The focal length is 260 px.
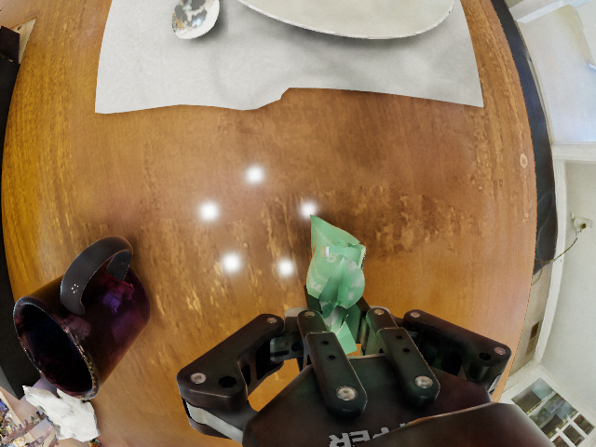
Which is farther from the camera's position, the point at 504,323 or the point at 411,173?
the point at 504,323

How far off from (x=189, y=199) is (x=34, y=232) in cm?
19.9

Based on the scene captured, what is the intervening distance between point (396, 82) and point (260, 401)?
0.32 metres

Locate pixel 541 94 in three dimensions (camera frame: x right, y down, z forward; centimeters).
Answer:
(150.8, -79.9, 96.8)

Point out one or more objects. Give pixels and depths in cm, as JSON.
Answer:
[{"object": "dark mug", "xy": [65, 311], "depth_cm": 10.6}, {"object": "silver spoon", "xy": [201, 18], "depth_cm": 15.2}, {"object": "crumpled white paper", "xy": [68, 407], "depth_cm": 19.9}]

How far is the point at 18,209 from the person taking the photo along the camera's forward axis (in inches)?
6.66

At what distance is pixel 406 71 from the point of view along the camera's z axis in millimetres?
176

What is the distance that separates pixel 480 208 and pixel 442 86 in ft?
0.38

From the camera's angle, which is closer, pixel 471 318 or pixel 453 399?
pixel 453 399

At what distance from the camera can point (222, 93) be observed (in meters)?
0.17

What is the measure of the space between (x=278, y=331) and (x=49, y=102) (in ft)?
0.97

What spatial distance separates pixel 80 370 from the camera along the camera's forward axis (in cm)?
13.3

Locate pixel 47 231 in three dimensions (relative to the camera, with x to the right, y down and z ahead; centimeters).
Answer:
(-25.4, 0.8, 17.8)

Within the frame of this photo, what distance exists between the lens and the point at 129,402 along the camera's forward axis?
21.9cm

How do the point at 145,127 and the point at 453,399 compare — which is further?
the point at 145,127

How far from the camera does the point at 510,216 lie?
21.0cm

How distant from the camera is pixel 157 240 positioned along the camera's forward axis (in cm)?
18.9

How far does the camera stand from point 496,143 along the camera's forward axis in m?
0.20
